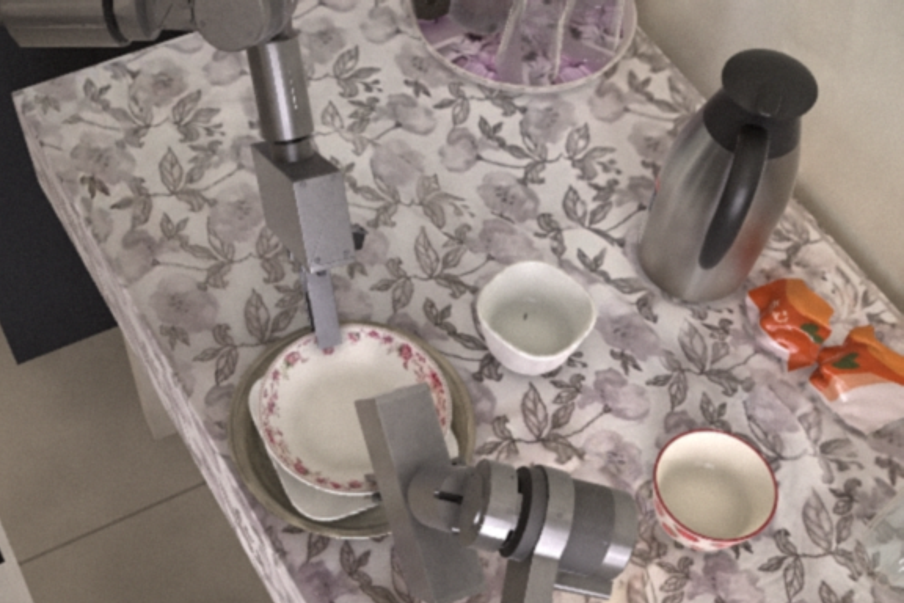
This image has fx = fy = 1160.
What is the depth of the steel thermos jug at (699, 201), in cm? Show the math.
Actual span ≈ 12.6 cm
Edge pixels: (655, 182), (771, 234)
Span in the image = √((771 − 655)² + (234 − 182)²) = 127 px
Distance = focal length × actual span / span in the image = 1160 × 12.6 / 127 = 115.1 cm
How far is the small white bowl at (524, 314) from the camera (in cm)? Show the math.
Actual span ≈ 11.3 cm
Edge pixels: (492, 354), (571, 276)
Span in the image = √((571 − 492)² + (354 − 276)²) = 111 px
Distance = focal length × actual span / span in the image = 1160 × 11.3 / 111 = 118.1 cm
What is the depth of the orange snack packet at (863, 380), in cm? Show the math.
Actual span ≈ 9.0 cm
Edge pixels: (832, 412), (893, 351)
Span in the image = √((893 − 832)² + (412 − 351)²) = 86 px
Distance = focal length × actual span / span in the image = 1160 × 9.0 / 86 = 121.4 cm
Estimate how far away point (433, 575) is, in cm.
87.0
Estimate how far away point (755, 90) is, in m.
1.04
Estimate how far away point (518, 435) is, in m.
1.15
